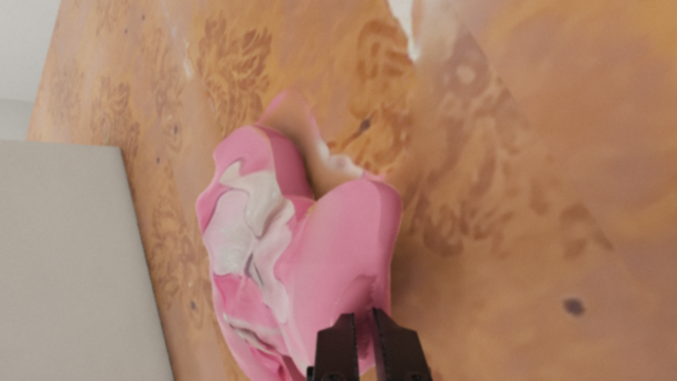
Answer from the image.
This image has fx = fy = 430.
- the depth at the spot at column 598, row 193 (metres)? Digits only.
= 0.170
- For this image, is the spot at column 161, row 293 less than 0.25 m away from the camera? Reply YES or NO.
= NO.
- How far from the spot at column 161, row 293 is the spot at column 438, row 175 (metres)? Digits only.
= 0.371
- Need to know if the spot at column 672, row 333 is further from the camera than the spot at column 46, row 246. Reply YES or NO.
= NO.
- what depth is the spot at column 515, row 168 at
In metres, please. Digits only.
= 0.193
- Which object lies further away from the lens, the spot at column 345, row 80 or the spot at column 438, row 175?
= spot at column 345, row 80
